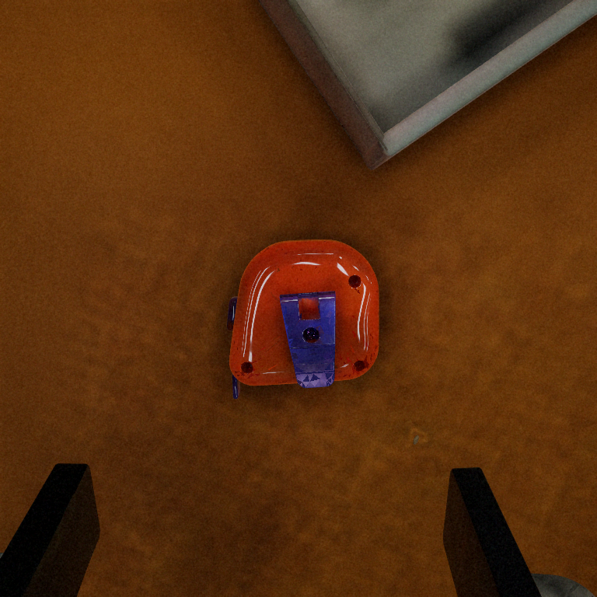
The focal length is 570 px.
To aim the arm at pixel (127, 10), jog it 6 cm to the left and 12 cm up.
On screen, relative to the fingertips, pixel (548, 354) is higher.
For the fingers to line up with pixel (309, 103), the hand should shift 1 cm to the right.
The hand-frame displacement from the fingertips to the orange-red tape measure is 0 cm to the right, 1 cm up and 6 cm forward.
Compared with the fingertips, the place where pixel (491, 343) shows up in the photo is higher.
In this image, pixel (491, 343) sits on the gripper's right.
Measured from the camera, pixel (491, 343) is 24 cm away.
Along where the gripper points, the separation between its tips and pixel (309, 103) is 12 cm.
